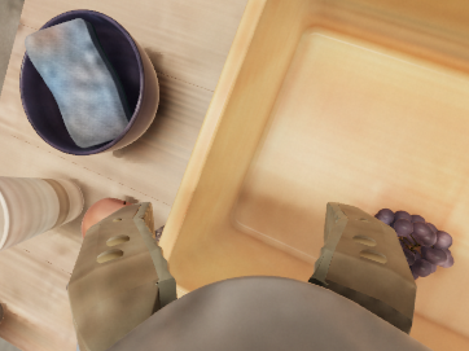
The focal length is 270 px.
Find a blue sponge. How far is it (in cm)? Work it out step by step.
Position in the image: (86, 108)
Opposite edges: (53, 95), (113, 66)
Size in pixels = √((113 − 53)² + (95 − 66)²) = 67 px
True size ≈ 6.8 cm
Depth = focal length × true size ÷ size in pixels = 270 × 6.8 ÷ 67 = 27.4 cm
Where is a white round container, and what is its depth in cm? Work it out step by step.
Position in the image: (31, 211)
Opposite edges: (8, 248), (12, 176)
Size in pixels = √((12 − 8)² + (248 − 176)²) = 72 px
True size ≈ 7.4 cm
Depth = focal length × true size ÷ size in pixels = 270 × 7.4 ÷ 72 = 27.8 cm
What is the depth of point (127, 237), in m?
0.086
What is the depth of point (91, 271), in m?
0.068
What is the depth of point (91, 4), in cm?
35.3
